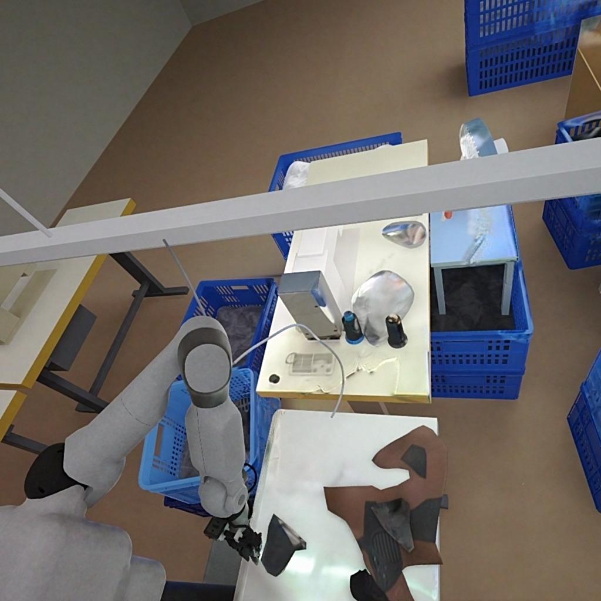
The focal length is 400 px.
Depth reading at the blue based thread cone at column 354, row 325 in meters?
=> 1.24 meters
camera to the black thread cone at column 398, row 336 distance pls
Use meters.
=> 1.20 meters
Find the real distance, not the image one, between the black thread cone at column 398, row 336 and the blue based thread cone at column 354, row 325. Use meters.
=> 0.14 meters
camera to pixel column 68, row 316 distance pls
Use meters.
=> 2.01 meters
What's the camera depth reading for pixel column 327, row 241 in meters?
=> 1.32 meters
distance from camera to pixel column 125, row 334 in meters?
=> 2.66 meters
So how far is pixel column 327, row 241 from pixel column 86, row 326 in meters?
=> 1.59 meters
